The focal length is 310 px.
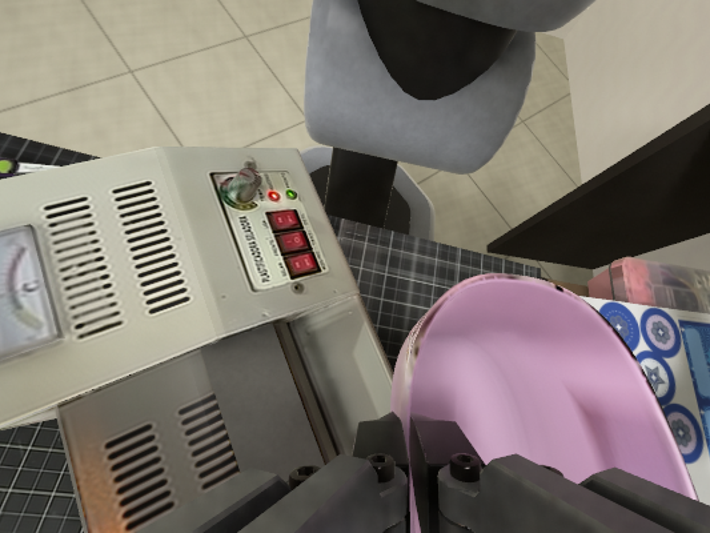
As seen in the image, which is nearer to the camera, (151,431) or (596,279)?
(151,431)

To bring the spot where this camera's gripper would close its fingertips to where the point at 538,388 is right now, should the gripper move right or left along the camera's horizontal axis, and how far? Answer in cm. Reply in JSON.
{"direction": "right", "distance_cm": 7.2}

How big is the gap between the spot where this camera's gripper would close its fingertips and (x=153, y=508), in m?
0.117

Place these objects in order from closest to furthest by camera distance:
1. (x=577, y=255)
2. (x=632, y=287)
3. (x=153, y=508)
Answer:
(x=153, y=508), (x=632, y=287), (x=577, y=255)

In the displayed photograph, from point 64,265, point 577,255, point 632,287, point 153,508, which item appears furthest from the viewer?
point 577,255

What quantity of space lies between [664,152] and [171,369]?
84.5cm

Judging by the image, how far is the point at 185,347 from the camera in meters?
0.164

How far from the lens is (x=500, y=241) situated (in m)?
1.068

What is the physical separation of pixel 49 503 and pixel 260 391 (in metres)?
0.187

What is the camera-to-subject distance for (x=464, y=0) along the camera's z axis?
165mm

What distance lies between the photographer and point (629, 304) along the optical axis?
0.864 feet

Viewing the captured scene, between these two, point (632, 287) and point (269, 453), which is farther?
point (632, 287)

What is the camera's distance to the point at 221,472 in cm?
15.2

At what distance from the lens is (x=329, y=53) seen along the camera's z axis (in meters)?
0.214

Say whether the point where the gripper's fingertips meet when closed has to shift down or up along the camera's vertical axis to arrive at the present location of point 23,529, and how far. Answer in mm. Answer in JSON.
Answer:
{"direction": "down", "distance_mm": 111}

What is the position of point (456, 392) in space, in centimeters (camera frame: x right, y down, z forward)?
(5.6, 6.8, 16.4)

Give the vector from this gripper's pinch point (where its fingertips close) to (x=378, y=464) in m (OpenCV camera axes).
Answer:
(-0.014, -0.025, -0.068)

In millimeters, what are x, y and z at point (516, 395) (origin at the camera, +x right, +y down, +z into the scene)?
(88, 69, 161)

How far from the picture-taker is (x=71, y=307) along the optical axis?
0.163 meters

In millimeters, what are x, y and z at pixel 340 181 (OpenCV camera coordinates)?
(-23, -165, 612)

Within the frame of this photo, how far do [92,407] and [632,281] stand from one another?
1.333 ft

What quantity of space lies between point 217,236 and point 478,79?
0.209 m

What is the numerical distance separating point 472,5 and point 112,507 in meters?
0.299

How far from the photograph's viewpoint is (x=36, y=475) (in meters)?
0.232

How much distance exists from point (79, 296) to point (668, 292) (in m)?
0.454

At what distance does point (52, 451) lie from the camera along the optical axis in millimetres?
237
